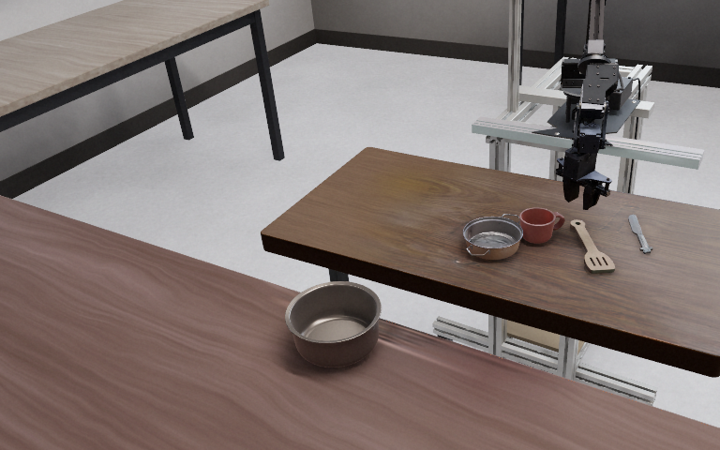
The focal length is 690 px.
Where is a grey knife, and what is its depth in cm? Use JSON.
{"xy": [640, 238], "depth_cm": 115.2}
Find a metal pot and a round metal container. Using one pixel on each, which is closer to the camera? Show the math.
Metal pot: at (313, 317), depth ~ 97.4 cm
Round metal container: at (477, 236), depth ~ 120.7 cm
Comparison: 97.4 < 120.7
Closer: metal pot
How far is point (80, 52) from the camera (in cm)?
246.2
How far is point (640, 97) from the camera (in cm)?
171.2
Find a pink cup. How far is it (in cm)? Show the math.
Pixel: (539, 226)
Opposite edges: (520, 225), (562, 225)
Size in the image = 562 - 520 = 42 px
Physical size ~ 7.5 cm
Depth = focal length * physical size / size in the image = 690 * 7.5 / 42 = 123.2 cm
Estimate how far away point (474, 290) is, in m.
1.084
